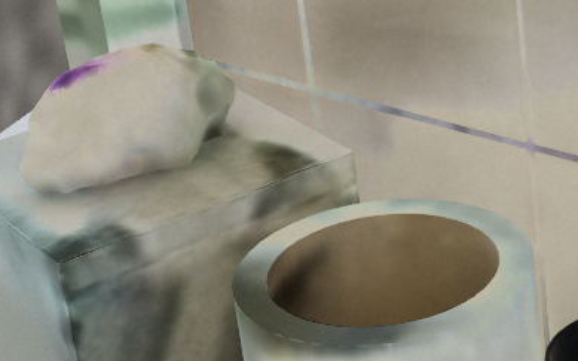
Give me the depth of the surface at (x=343, y=214). Answer: The estimated depth of the surface at (x=343, y=214) from the camera is 37.4 cm.
Give me the depth of the surface at (x=416, y=268). Answer: The estimated depth of the surface at (x=416, y=268) from the camera is 37.6 cm.
Give me the depth of the surface at (x=434, y=257). Answer: The estimated depth of the surface at (x=434, y=257) from the camera is 37.3 cm.
Give me the depth of the surface at (x=141, y=346). Answer: The estimated depth of the surface at (x=141, y=346) from the camera is 68.3 cm.
Give me the depth of the surface at (x=338, y=219). Answer: The estimated depth of the surface at (x=338, y=219) from the camera is 37.3 cm.
Give me the depth of the surface at (x=14, y=308). Answer: The estimated depth of the surface at (x=14, y=308) from the camera is 71.5 cm.
Tell me if the surface at (x=60, y=248) is beyond 41 cm from the camera. (Y/N) Answer: Y
Distance between the surface at (x=338, y=219) and the surface at (x=141, y=346) please Answer: The actual distance between the surface at (x=338, y=219) and the surface at (x=141, y=346) is close to 32.0 cm.
